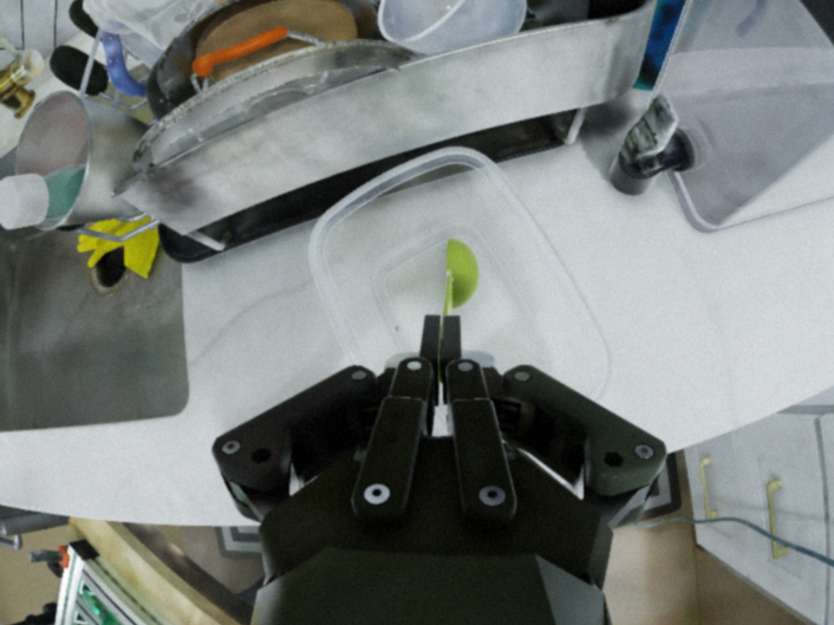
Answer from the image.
Moving straight along its axis, the tool tip reaches the level of the dish rack at [262, 155] after 0.038 m.
The approach depth from the fingertips to the translucent cup at [475, 7] is about 0.012 m.
The arm's lateral step to align the jaws with the translucent cup at [475, 7] is 0.013 m right.
For a straight-on approach to the dish rack at [262, 155], shift the end effector 0.087 m left and 0.074 m up.
